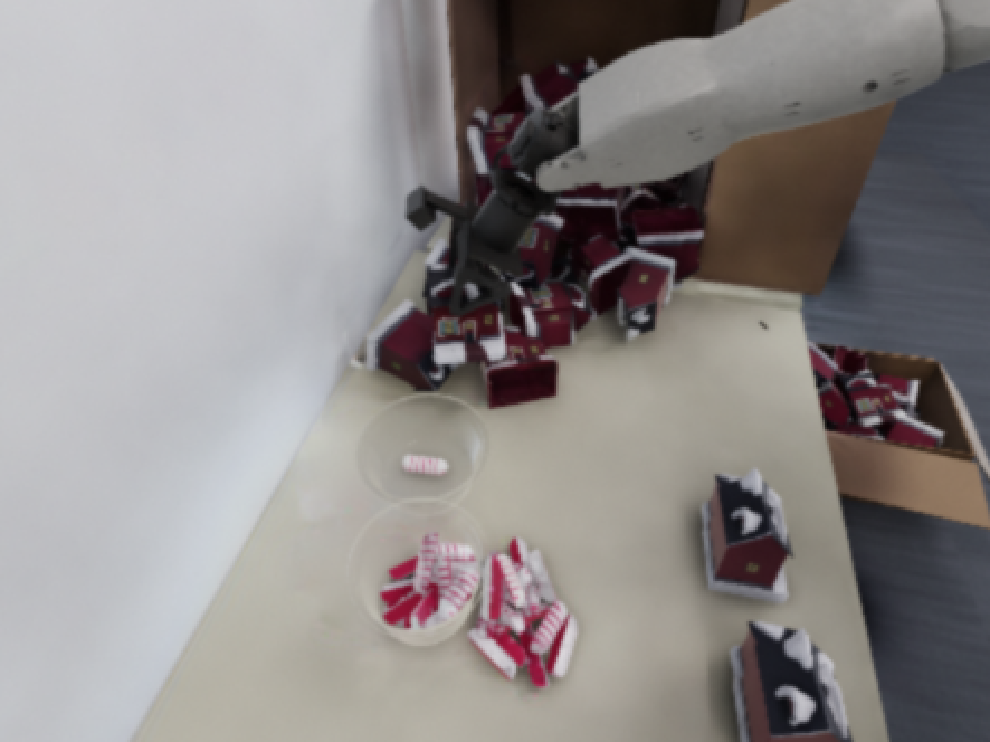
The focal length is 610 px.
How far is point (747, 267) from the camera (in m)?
0.902
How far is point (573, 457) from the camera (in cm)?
71.7
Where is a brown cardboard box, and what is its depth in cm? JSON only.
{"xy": [908, 477], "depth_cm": 123.8}
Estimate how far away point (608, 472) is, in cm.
69.8
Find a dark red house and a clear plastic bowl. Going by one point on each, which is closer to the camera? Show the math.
Dark red house: at (506, 387), depth ~ 79.8 cm
Clear plastic bowl: at (410, 515), depth ~ 60.6 cm
Compare the depths: 60.6 < 79.8
Answer: clear plastic bowl
